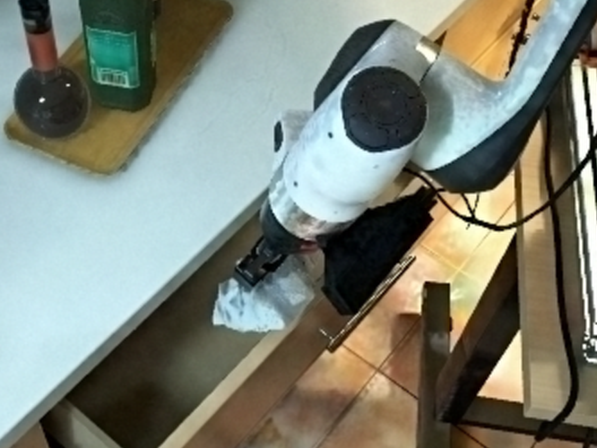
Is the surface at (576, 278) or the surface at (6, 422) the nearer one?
surface at (6, 422)
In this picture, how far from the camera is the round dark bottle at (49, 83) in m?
0.956
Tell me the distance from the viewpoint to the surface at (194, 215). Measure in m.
0.977
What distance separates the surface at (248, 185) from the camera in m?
1.012
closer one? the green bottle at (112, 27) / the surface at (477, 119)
surface at (477, 119)
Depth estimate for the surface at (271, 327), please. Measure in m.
0.904
